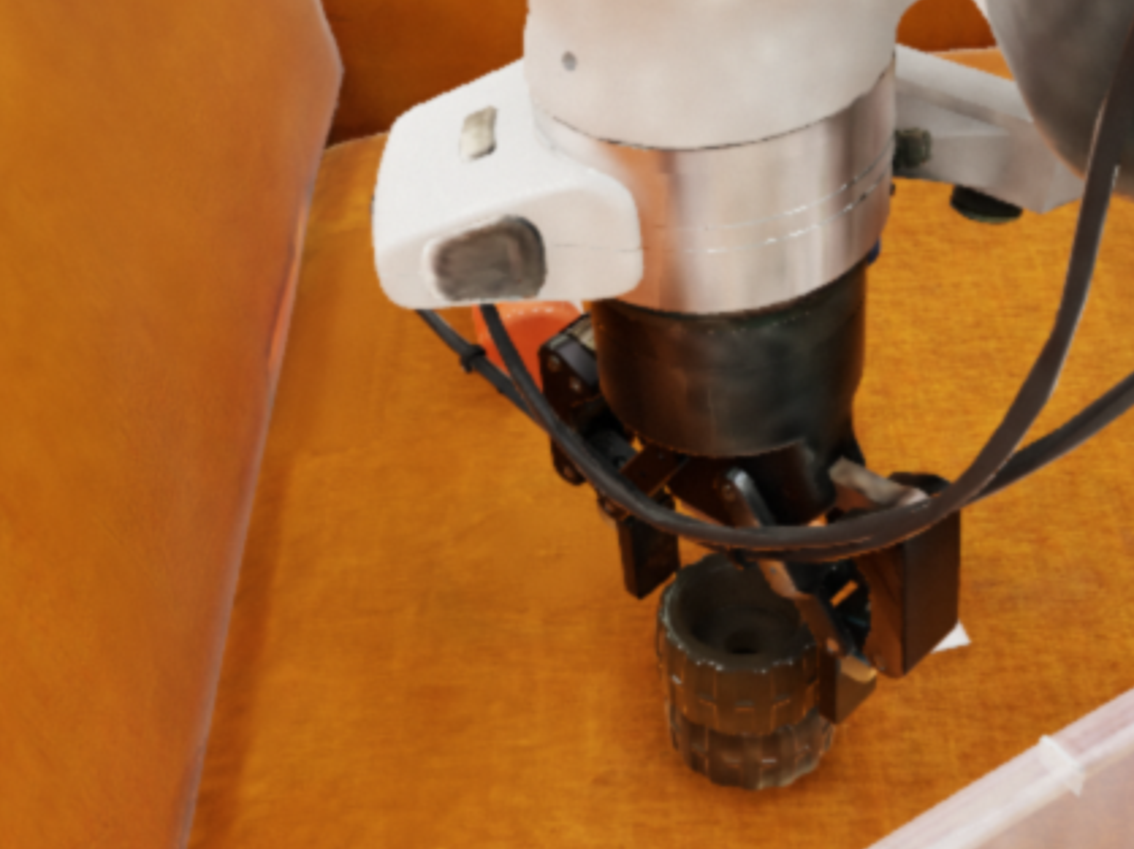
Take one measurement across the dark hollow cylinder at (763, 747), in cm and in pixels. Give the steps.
Actual size ≈ 5.5 cm
Edges: (670, 742), (826, 751)
Size in the image = sqrt((826 - 670)^2 + (751 - 742)^2) = 156 px
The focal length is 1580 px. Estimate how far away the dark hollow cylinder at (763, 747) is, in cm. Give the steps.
Depth = focal length * actual size / size in the image = 1580 * 5.5 / 156 = 55.7 cm
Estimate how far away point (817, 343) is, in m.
0.404
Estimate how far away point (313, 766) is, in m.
0.587
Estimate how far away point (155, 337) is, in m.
0.578
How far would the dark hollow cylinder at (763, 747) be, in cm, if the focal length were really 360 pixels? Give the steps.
Depth = focal length * actual size / size in the image = 360 * 5.5 / 156 = 12.7 cm
